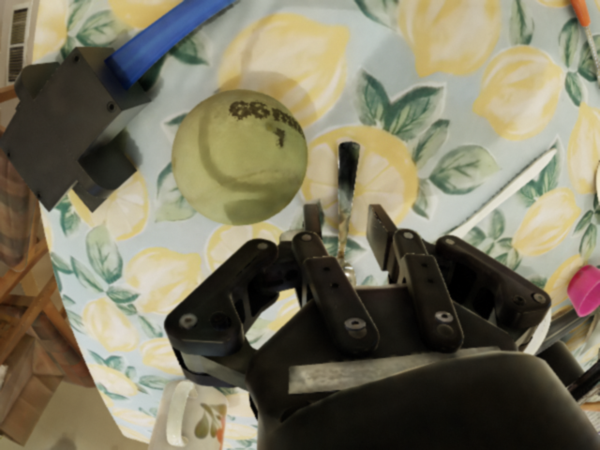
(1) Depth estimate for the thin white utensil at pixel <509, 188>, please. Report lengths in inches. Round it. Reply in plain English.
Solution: I'd say 7 in.
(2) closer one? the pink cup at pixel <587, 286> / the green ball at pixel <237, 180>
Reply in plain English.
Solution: That's the green ball.
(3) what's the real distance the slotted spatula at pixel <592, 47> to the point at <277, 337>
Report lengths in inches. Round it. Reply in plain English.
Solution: I get 11 in.
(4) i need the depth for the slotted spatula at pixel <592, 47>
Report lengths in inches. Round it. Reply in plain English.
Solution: Roughly 5 in.
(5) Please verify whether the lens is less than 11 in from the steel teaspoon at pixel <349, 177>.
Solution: Yep
